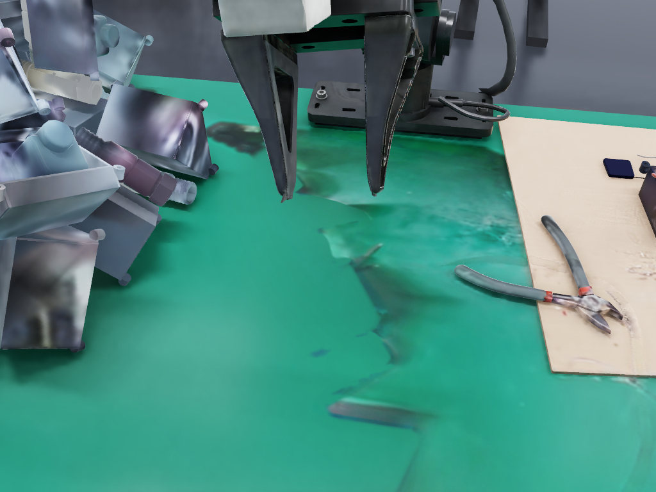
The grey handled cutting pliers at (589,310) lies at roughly 0.537 m from the camera.
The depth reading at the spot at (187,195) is 0.643 m.
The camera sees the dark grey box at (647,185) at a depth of 0.624 m.
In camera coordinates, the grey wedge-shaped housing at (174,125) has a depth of 0.605 m.
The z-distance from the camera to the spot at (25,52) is 0.704 m.
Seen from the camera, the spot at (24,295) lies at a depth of 0.476 m.
